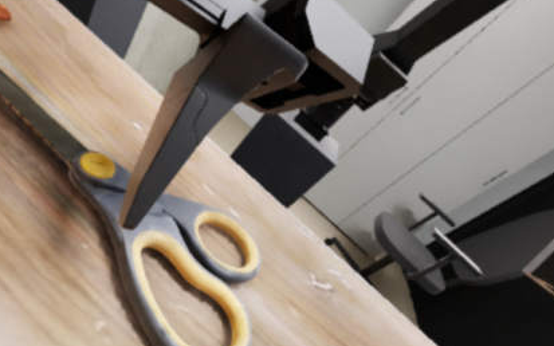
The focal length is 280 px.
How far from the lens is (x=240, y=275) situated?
0.146 meters

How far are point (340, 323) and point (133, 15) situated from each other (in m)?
0.667

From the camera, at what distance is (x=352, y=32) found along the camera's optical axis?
0.108 m

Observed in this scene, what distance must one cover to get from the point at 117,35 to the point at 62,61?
0.473 metres

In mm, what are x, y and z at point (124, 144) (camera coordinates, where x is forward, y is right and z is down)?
(166, -100, -19)

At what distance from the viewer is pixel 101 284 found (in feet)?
0.330

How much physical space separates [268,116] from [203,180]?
0.288m

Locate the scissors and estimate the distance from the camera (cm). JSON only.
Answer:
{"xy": [158, 228], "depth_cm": 12.5}

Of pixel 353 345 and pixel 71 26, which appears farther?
pixel 71 26

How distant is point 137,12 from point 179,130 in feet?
2.111

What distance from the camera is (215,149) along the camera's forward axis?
0.243 meters

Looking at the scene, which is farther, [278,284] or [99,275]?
[278,284]

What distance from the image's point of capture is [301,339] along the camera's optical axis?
0.160 meters

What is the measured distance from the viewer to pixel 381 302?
25.5 centimetres

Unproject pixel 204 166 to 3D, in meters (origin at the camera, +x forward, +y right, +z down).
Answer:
(0.212, -0.059, -0.005)

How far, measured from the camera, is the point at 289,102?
0.457 feet

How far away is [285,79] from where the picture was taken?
10.2 centimetres

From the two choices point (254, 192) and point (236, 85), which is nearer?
point (236, 85)
